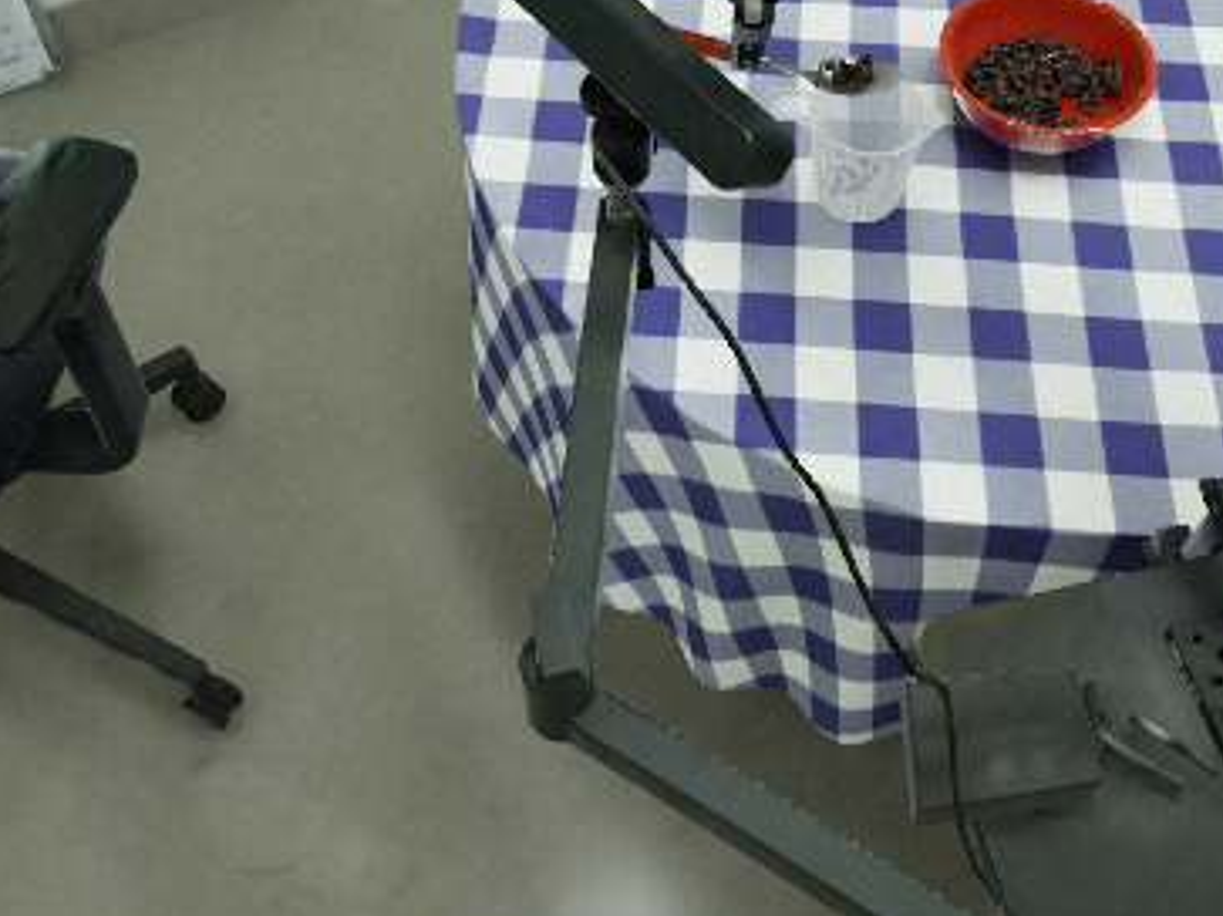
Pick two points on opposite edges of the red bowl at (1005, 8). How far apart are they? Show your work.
Real size ≈ 16.3 cm
Edges: (939, 67), (1154, 67)
Size in the image = 1154 - 939 = 215 px
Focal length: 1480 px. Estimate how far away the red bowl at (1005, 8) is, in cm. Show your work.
Distance from the camera = focal length × real size / size in the image = 1480 × 16.3 / 215 = 112.2 cm
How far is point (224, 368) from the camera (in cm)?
188.8
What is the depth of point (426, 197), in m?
2.06
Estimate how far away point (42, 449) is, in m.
1.36
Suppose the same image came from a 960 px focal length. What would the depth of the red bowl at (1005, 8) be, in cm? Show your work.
Distance from the camera = focal length × real size / size in the image = 960 × 16.3 / 215 = 72.8 cm
